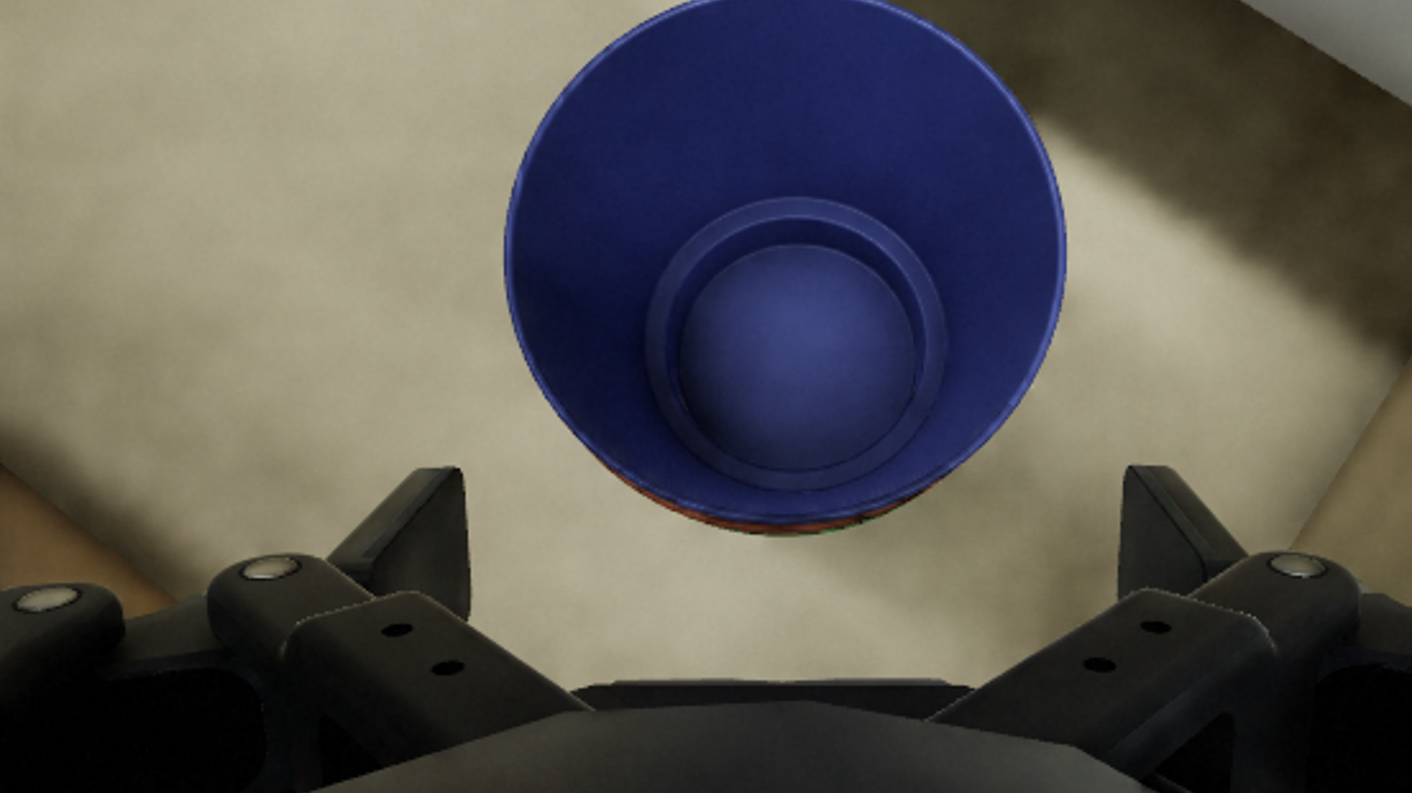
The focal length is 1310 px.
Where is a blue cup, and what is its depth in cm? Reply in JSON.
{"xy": [730, 164], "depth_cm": 23.1}
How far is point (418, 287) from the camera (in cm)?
29.6
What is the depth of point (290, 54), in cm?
30.8
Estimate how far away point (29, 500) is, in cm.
27.7
